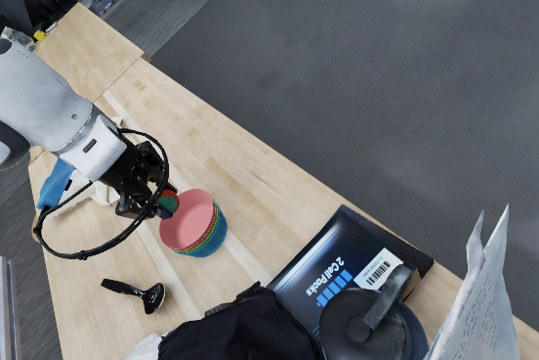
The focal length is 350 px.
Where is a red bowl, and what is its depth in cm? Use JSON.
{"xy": [194, 216], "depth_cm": 68.9}
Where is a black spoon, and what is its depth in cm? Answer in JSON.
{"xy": [154, 294], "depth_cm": 66.9}
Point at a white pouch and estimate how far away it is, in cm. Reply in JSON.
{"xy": [485, 316], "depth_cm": 22.6}
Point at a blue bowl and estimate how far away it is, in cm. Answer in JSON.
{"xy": [202, 252], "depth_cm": 63.2}
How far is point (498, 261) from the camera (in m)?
0.224
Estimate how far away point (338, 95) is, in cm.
206.7
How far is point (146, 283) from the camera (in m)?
0.699
